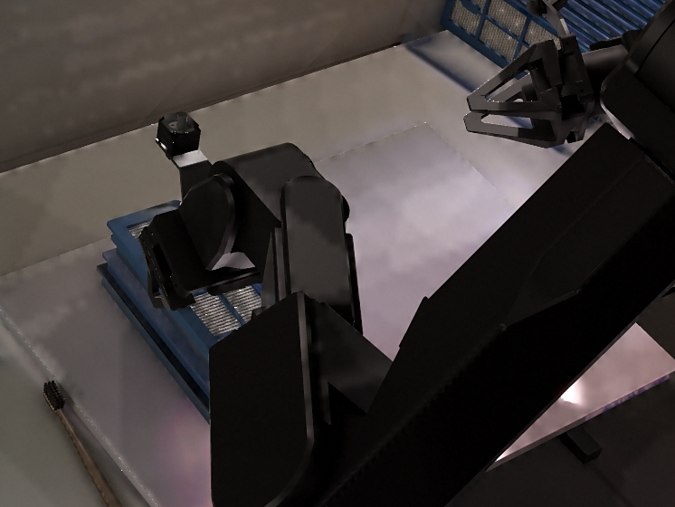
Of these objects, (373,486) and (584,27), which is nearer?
(373,486)

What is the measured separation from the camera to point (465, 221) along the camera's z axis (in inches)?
72.59

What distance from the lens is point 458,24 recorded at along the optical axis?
2.070m

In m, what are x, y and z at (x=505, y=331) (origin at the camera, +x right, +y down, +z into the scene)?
(0.095, 0.044, 1.101)

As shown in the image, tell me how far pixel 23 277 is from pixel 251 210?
0.377 m

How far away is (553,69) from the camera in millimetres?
1658

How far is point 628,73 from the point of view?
44.38 inches

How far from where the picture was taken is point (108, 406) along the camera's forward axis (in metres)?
1.587

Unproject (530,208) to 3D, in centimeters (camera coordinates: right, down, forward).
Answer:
(11.4, -2.6, 114.6)

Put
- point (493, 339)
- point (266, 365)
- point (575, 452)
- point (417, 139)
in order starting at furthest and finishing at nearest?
point (575, 452) > point (417, 139) > point (266, 365) > point (493, 339)

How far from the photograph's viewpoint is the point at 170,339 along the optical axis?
63.24 inches

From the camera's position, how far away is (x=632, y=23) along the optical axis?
200.8 cm

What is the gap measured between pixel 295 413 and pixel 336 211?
0.226 metres

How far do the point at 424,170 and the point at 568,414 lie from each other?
318mm

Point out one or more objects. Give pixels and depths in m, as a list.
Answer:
- toothbrush [116,505]: 1.518 m
- blue filter [149,333]: 1.630 m

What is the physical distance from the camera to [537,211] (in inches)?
44.88

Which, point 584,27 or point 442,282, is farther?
point 584,27

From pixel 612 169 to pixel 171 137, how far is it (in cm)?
45.9
